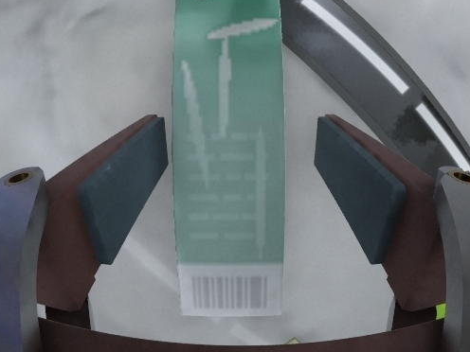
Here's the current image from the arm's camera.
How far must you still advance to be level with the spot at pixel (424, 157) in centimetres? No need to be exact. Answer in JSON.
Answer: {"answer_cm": 3}
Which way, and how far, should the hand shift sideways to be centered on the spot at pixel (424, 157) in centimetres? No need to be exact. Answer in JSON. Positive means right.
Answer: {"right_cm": 11}
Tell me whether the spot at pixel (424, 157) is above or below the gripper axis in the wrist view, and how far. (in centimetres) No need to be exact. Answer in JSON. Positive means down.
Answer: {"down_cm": 2}
